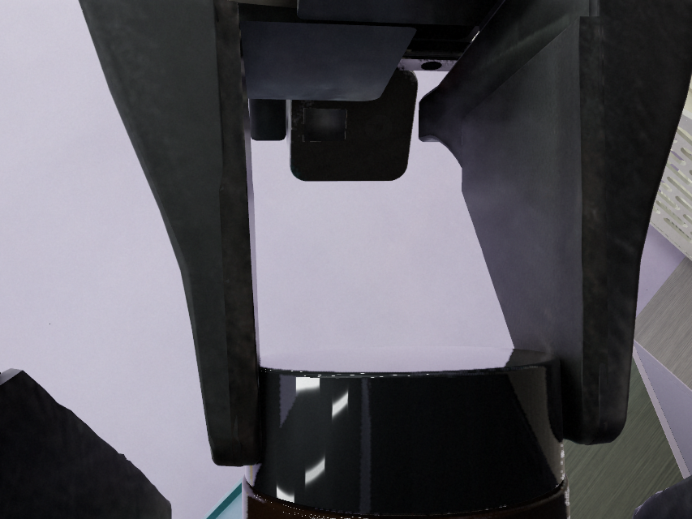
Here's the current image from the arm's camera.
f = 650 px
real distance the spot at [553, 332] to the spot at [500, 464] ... 1.0 in.
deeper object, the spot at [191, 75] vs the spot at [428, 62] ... The spot at [428, 62].
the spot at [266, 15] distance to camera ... 5.3 in.
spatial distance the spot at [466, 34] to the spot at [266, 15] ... 2.5 in.
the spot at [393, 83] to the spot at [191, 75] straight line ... 5.4 in.
